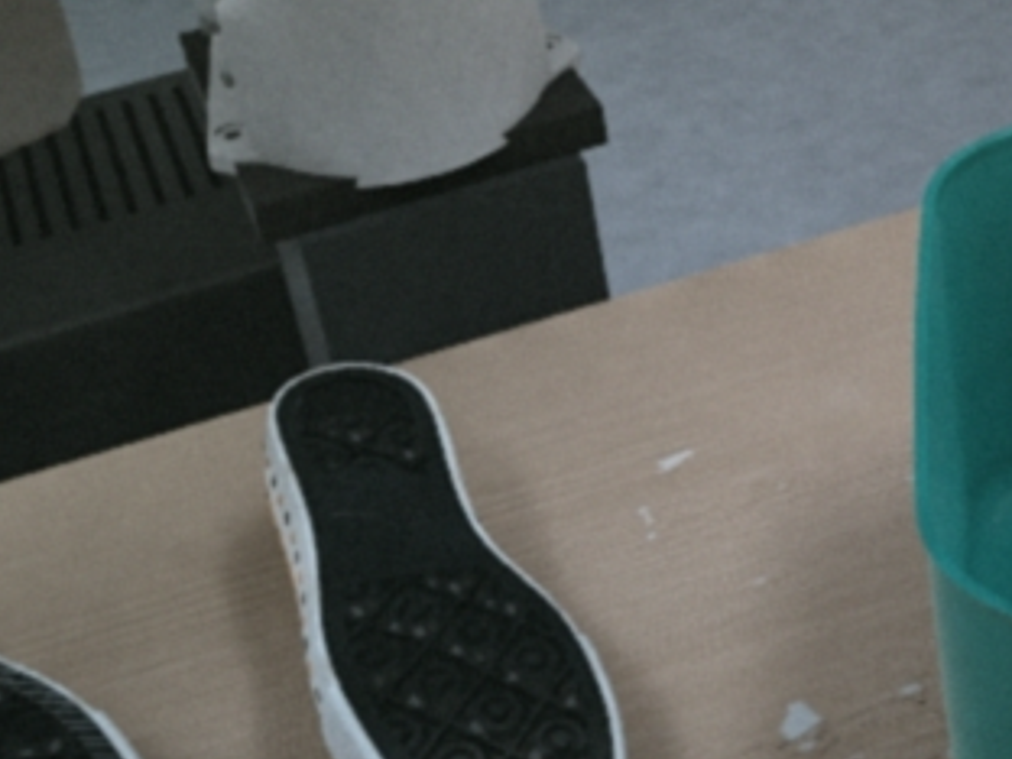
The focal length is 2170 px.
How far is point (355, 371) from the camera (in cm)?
79.9
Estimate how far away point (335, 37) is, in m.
0.98
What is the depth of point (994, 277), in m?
0.75
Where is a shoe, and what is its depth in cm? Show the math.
Position in the image: (397, 673)
Endpoints: (305, 650), (547, 593)
Size in pixels = √((547 − 305)² + (650 − 593)²) = 249 px
Actual size ≈ 7.9 cm
Distance = focal length × actual size / size in pixels = 2170 × 7.9 / 249 = 68.8 cm
